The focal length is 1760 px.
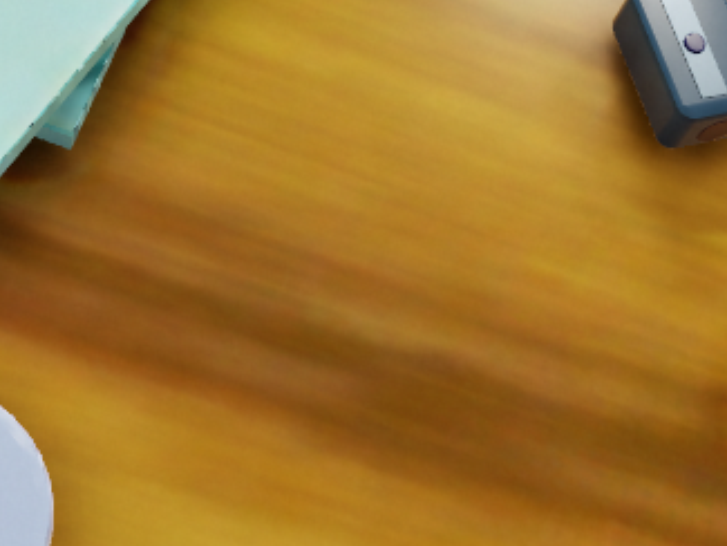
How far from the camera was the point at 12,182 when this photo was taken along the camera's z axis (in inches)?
10.65

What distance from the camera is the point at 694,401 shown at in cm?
27.8

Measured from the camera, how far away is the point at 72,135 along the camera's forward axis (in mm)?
271

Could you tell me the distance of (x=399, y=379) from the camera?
10.61 inches

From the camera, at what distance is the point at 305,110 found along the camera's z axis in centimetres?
28.6

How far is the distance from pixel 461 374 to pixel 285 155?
0.148 ft

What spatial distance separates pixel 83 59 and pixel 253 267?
0.040 meters

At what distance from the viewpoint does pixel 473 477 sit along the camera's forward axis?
0.265 metres

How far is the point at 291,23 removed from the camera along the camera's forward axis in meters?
0.292

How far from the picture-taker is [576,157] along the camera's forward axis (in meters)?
0.292

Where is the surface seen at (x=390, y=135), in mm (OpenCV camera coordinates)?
(4, -22, 287)

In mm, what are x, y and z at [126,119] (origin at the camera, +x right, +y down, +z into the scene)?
(-37, -24, 279)
